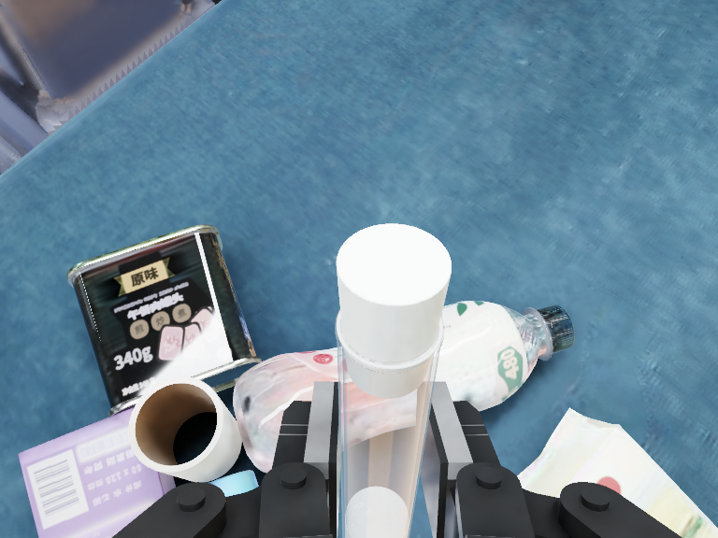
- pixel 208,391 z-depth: 12.4 inches
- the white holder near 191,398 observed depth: 14.1 inches
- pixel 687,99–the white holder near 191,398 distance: 17.9 inches
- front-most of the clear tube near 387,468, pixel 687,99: The clear tube near 387,468
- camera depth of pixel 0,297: 16.6 inches
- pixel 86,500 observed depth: 13.5 inches
